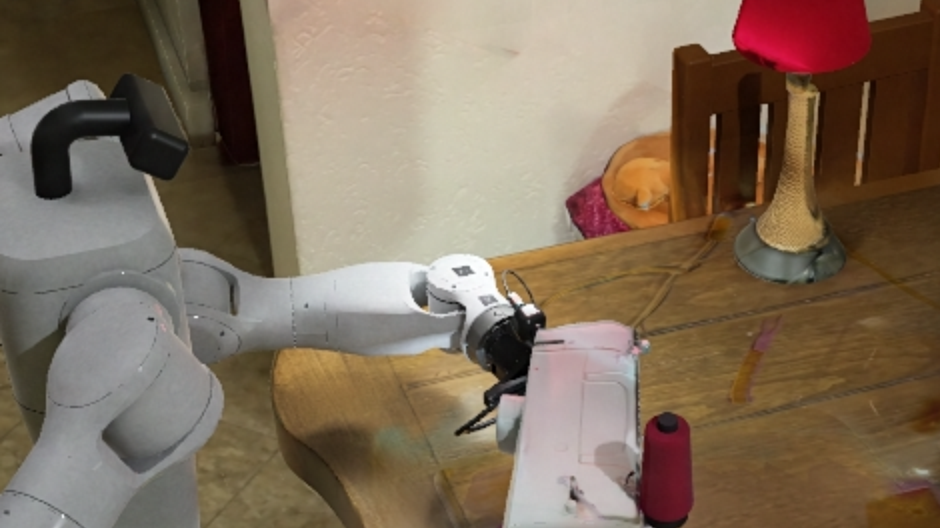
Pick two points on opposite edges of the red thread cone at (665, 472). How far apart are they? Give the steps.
Real size ≈ 4.5 cm
Edge pixels: (642, 472), (691, 472)
Size in pixels = 691 - 642 = 49 px
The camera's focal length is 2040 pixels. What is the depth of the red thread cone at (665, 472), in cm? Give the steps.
Distance = focal length × real size / size in pixels = 2040 × 4.5 / 49 = 187.3 cm
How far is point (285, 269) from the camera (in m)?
3.481
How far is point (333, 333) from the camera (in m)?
2.322
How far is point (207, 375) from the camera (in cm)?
180.4
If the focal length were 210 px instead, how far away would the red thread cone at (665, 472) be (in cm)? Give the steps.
Distance = focal length × real size / size in pixels = 210 × 4.5 / 49 = 19.3 cm
